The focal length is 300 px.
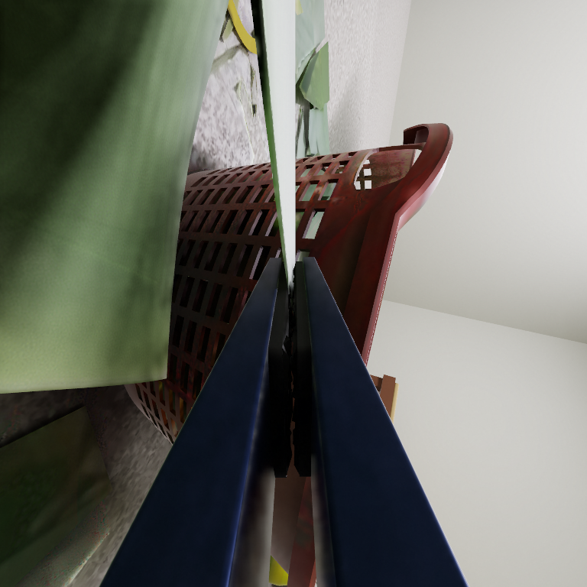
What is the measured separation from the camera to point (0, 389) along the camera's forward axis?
3.82 inches

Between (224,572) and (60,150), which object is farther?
(60,150)

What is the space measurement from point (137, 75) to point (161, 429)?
269mm

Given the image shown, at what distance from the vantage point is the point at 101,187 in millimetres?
118

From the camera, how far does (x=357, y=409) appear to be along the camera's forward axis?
0.029m

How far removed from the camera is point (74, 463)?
25.7cm

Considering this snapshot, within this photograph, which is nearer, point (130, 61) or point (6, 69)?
point (6, 69)

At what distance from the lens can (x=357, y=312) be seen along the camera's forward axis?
133 millimetres

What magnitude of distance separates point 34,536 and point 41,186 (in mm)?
294

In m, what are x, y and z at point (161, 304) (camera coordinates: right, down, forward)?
(-0.073, 0.006, 0.164)

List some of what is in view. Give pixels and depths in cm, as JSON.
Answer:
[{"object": "loose banana leaf scraps", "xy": [318, 131], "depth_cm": 63.0}, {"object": "yellow ribbon", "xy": [238, 24], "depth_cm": 33.6}, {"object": "red plastic basket", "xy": [348, 239], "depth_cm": 16.5}]

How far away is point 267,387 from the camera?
0.039 metres

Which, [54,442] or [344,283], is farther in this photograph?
[54,442]

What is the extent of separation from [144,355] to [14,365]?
0.179 feet

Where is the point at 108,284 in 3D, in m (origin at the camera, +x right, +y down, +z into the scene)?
(-0.080, -0.004, 0.128)

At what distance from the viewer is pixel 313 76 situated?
0.528 meters

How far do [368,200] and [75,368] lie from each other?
0.547 feet

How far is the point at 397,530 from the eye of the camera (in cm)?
1.9
